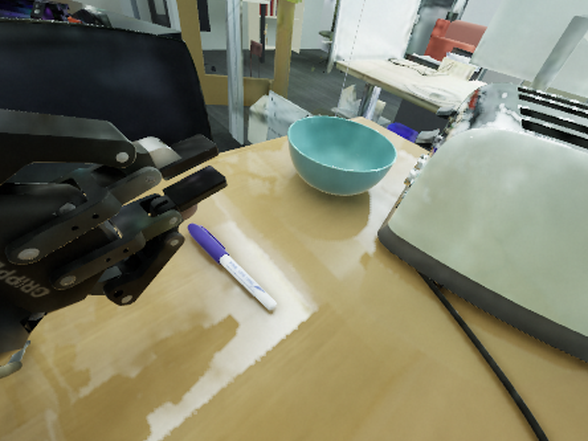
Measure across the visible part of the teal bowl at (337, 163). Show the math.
Actual size ≈ 14.5 cm
Edge pixels: (289, 144), (389, 169)
Size in the image = √((389 − 289)² + (169 − 144)²) = 103 px
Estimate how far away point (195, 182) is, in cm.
17.9
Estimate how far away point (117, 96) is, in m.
0.417
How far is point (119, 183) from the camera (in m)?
0.128
